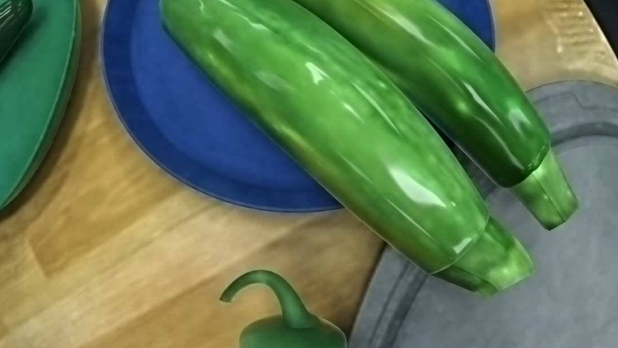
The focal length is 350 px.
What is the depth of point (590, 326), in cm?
14.9
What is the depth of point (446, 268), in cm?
9.9
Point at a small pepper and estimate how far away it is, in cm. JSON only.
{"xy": [8, 19], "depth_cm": 13.0}
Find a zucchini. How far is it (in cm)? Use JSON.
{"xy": [490, 135], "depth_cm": 10.2}
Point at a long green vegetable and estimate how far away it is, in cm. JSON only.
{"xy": [294, 46], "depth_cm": 9.9}
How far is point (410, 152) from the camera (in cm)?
9.3
